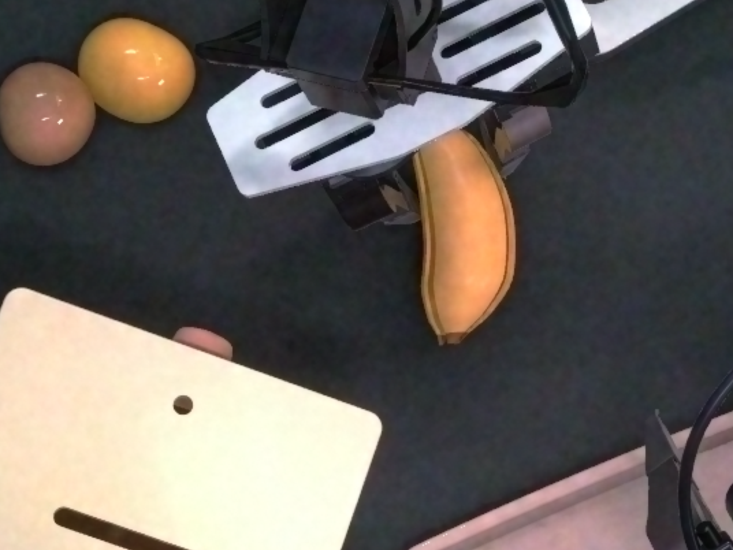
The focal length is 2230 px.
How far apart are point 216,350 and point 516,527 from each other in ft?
0.521

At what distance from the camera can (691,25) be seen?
3.290 ft

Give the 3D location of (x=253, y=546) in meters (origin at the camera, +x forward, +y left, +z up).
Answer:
(0.828, 0.042, -0.101)

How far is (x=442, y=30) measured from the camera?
859 millimetres

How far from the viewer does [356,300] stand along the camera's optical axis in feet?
3.156

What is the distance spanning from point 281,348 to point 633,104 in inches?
7.61

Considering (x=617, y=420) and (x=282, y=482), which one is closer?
(x=282, y=482)

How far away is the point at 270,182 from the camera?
854 millimetres

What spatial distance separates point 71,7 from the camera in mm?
971

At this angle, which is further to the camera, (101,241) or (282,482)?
(101,241)

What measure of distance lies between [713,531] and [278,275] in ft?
1.095

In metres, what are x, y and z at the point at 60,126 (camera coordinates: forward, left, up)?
(0.938, 0.127, 0.062)

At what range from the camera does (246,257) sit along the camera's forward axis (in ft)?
3.149

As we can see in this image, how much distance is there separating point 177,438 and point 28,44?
221mm

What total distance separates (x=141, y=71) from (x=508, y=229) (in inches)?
6.63

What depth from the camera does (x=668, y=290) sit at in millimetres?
979

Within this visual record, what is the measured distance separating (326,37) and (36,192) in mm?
222

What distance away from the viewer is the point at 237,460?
83.3cm

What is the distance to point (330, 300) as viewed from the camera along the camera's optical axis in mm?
961

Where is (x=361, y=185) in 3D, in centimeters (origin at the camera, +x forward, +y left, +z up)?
(88.2, 0.2, 3.5)
